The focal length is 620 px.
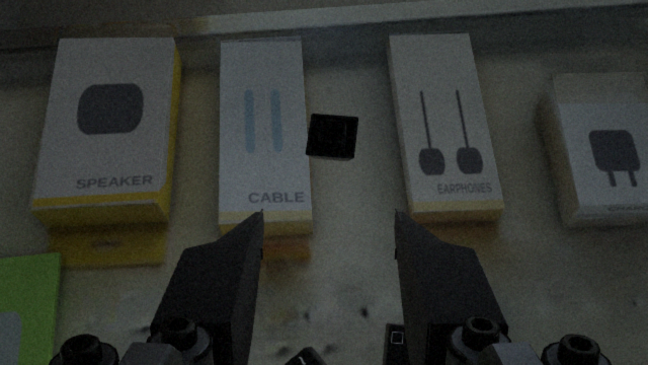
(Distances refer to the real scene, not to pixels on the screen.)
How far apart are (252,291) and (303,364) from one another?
72 mm

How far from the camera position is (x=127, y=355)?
0.08 meters

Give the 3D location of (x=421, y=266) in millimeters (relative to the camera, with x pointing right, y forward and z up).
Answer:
(18, 114, -15)

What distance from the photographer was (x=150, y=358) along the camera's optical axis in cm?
7.6

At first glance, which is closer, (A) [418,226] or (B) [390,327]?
(A) [418,226]

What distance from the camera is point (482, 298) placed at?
10.3 cm

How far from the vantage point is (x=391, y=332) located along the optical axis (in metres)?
0.20

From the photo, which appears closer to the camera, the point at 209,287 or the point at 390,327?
the point at 209,287

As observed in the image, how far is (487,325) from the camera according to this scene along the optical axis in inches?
3.55

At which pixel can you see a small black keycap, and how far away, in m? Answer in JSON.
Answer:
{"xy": [323, 134], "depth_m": 0.232}

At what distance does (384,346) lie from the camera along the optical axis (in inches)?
7.93

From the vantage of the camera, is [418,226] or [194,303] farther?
[418,226]

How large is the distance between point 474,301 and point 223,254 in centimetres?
4.7

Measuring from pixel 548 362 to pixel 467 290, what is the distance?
22 mm

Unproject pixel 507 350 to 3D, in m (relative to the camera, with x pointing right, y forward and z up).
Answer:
(0.023, 0.077, -0.021)

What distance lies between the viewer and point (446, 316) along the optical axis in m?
0.10

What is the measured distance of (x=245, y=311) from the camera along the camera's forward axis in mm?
116
